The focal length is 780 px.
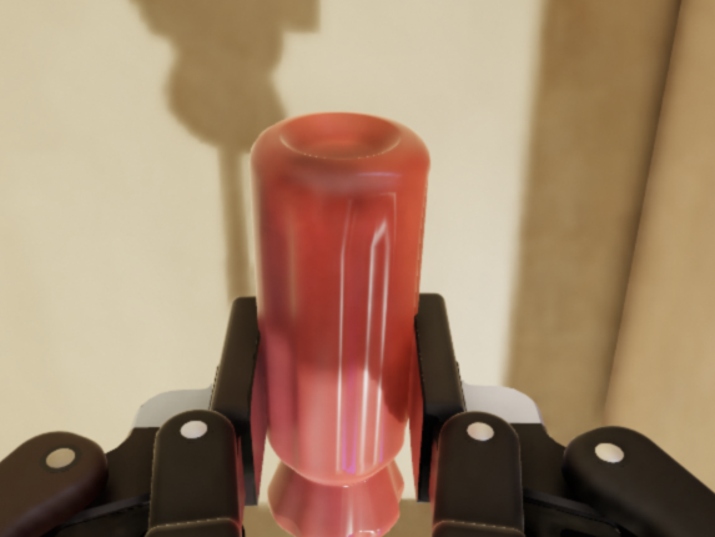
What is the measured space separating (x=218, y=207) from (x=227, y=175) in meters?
0.011

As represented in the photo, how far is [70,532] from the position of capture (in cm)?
10.8

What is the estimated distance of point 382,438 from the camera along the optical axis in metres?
0.146

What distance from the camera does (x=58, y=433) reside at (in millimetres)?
114

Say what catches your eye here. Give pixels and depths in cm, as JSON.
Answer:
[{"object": "red screwdriver", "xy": [330, 249], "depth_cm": 12.1}]

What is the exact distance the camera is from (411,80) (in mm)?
208

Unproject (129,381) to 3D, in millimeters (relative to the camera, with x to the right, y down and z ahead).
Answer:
(-75, 37, 253)

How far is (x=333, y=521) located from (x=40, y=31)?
141 mm

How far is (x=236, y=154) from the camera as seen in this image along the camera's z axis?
0.216 metres

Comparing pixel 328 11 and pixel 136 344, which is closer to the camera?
pixel 328 11

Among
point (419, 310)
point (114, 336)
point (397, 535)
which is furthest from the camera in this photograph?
point (397, 535)

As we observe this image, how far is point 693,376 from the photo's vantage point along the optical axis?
0.655 ft

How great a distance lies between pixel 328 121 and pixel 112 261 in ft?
0.393

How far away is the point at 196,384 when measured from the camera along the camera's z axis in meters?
0.255

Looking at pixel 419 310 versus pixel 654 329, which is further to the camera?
pixel 654 329

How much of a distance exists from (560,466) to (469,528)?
2.7 centimetres

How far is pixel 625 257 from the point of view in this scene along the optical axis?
0.237 meters

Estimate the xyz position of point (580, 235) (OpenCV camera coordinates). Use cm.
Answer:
(6.7, -1.0, 23.3)
